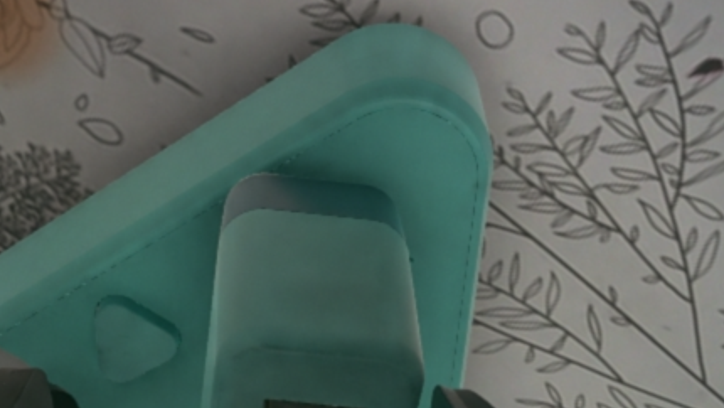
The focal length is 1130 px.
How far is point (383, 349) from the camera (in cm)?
13.4
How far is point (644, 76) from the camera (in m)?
0.186
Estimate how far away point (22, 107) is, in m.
0.218
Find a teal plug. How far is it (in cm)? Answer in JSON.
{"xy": [342, 326], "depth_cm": 13.7}
